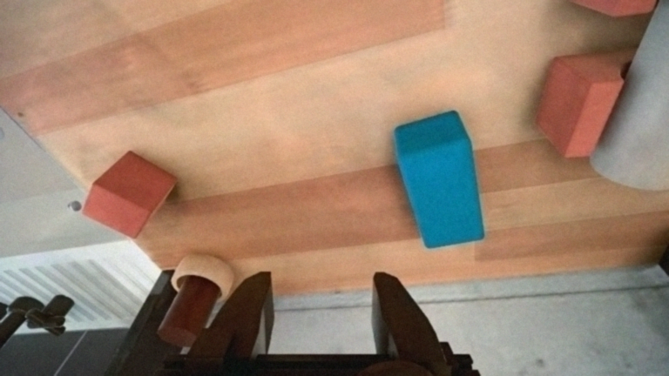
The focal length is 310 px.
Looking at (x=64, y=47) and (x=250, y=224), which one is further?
(x=250, y=224)

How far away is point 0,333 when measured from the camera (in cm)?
27.3

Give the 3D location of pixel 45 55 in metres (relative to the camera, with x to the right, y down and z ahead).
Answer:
(-0.132, -0.061, 0.144)

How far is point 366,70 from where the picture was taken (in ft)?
0.444

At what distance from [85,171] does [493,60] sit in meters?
0.226

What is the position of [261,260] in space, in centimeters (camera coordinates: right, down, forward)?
(-5.3, 5.3, 22.8)

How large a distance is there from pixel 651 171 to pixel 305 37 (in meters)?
0.136

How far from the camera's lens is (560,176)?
0.526 feet

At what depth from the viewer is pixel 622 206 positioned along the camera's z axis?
169mm

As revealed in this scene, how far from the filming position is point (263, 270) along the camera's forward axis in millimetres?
235

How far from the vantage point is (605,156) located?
4.71 inches

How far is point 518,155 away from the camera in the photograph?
155 mm

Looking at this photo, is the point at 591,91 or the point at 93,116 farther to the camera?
the point at 93,116

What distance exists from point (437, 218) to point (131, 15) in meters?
0.159

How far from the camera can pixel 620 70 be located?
10.9 centimetres

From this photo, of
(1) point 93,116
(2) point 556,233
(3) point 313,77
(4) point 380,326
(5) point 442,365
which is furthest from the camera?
(2) point 556,233

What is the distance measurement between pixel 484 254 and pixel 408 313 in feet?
0.387
